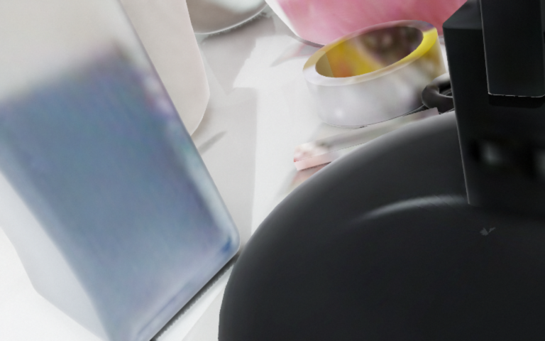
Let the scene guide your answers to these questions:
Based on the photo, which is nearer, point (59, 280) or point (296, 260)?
point (296, 260)

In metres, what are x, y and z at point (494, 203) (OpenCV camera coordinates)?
(0.061, 0.009, 0.173)

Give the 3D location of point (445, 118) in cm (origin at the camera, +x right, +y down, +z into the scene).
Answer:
(6.3, -1.9, 23.1)

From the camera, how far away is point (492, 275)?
0.154 m

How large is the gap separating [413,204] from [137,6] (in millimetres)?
178

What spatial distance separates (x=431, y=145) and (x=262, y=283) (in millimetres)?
76

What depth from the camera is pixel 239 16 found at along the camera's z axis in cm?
51.6

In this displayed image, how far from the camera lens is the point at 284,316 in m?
0.170

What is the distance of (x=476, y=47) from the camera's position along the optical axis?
5.80 inches

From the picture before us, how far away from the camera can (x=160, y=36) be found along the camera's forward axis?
1.044 ft

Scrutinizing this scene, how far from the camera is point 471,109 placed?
0.521 feet

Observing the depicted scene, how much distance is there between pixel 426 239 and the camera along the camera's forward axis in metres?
0.173

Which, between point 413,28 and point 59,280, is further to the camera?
point 413,28

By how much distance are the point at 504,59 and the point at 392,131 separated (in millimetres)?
96

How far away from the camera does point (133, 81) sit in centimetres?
20.2

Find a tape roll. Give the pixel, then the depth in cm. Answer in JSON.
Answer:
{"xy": [362, 89], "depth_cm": 29.5}

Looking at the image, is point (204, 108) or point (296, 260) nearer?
point (296, 260)

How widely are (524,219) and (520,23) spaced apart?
0.056 metres
